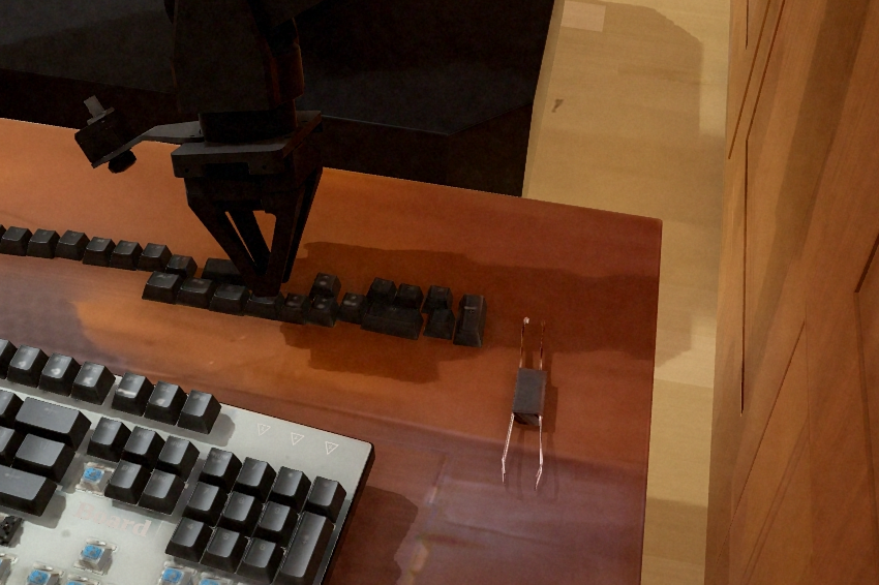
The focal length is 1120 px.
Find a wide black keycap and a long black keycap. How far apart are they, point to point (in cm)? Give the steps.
Wide black keycap: pixel (4, 480), depth ≈ 57.2 cm
Long black keycap: pixel (470, 314), depth ≈ 71.0 cm
Offset in the image plane ≈ 25.3 cm
Depth offset = 71.0 - 57.2 = 13.8 cm
Straight-line distance = sqrt(offset in the image plane^2 + depth offset^2) = sqrt(25.3^2 + 13.8^2) = 28.8 cm
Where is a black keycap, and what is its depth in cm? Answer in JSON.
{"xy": [220, 303], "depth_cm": 70.9}
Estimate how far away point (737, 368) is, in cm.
79.5
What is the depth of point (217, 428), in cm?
60.5
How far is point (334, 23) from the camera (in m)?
1.006
